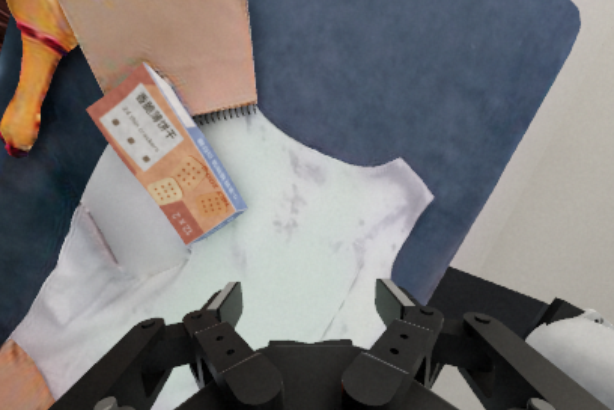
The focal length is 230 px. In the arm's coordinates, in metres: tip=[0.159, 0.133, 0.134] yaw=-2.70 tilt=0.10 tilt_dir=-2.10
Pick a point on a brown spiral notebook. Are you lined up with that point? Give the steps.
Brown spiral notebook: at (109, 24)
Spot straight below the gripper: (294, 241)
Error right in the picture: about -0.203 m
Error up in the picture: about 0.270 m
Picture right, in the arm's axes = (cos(yaw), sin(yaw)) = (cos(-2.70), sin(-2.70)) = (-0.904, -0.427)
Picture up, in the arm's axes = (-sin(yaw), cos(yaw)) = (0.427, -0.904)
Move = error right * picture right + error up * picture up = -0.203 * (-0.904, -0.427) + 0.270 * (0.427, -0.904) = (0.299, -0.157) m
New position = tip + move = (0.159, 0.133) + (0.299, -0.157) = (0.458, -0.024) m
Length of the move = sqrt(0.299^2 + (-0.157)^2) = 0.338 m
Lined up (within 0.02 m)? 0.338 >= 0.02, so no
